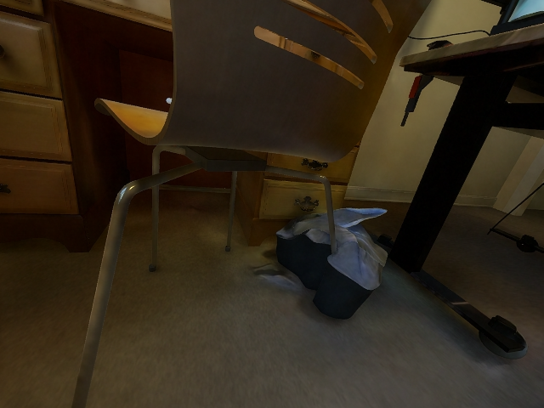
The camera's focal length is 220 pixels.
**Question:** 100 centimetres: is point (11, 299) farther than that from the camera? Write 1 for yes and 0 for no.
**Answer:** 0

**Question:** Tell me how far it is between point (11, 299) and the chair located at (212, 58). [cm] Number only.
**Answer:** 70.5

**Question:** distance from camera to point (377, 303) in cm? Number only.
**Answer:** 69.3

